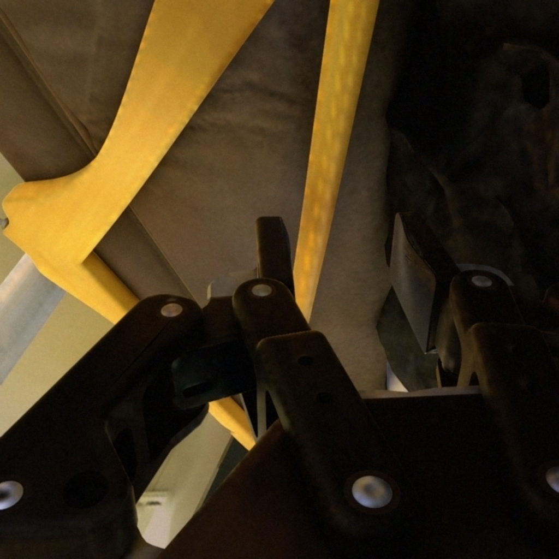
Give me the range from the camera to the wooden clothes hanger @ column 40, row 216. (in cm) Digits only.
25.6
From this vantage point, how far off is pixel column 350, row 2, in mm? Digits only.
108
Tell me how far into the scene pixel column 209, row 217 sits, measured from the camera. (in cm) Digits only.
21.7
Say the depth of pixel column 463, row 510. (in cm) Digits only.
8.0
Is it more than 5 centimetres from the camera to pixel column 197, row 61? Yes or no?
Yes.
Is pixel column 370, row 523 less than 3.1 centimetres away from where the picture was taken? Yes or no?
No.
